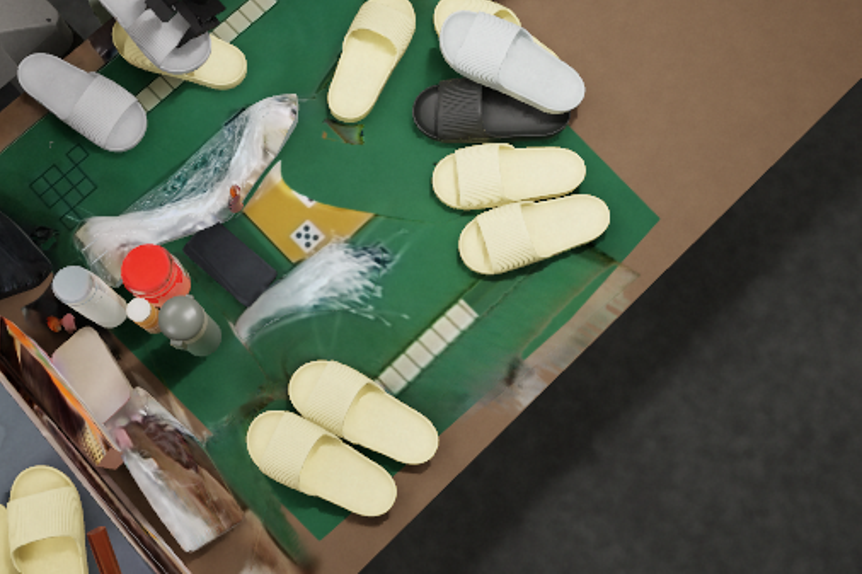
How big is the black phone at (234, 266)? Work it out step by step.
True size: about 15.6 cm
Endpoints: (196, 233), (263, 291)
Apparent size = sqrt((263 - 196)^2 + (291 - 233)^2) = 89 px
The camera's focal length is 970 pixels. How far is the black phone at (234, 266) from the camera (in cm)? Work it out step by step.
Depth = focal length * true size / apparent size = 970 * 15.6 / 89 = 170.0 cm
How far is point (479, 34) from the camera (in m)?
1.581
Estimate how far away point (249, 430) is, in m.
1.553
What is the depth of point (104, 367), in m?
1.560
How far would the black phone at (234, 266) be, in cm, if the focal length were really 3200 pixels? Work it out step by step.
Depth = focal length * true size / apparent size = 3200 * 15.6 / 89 = 560.9 cm
